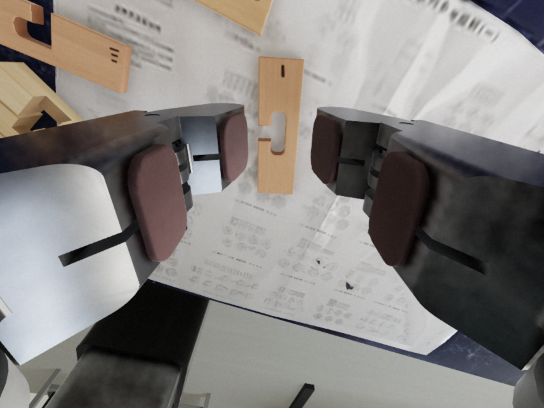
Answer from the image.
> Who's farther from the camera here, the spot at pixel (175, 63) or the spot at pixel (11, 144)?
The spot at pixel (175, 63).
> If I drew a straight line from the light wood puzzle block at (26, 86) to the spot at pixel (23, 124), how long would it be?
Approximately 1.2 in.
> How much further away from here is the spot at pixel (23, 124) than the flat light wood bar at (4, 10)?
Approximately 1.1 in.
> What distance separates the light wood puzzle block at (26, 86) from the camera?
Approximately 6.6 in.
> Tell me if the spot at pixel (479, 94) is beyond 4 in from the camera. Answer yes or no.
Yes.
